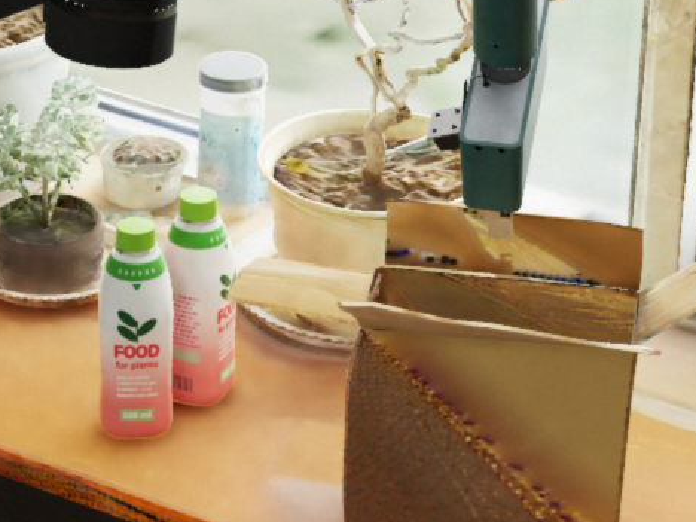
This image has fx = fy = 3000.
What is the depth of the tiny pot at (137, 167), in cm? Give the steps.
True size: about 7.4 cm
Opposite edges: (102, 172), (182, 172)
Size in pixels = 182 - 102 = 80 px
Distance from the camera = focal length * true size / size in pixels = 3000 * 7.4 / 80 = 277.5 cm
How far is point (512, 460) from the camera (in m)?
2.294
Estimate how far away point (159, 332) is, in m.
2.418
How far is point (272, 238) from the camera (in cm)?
263.7
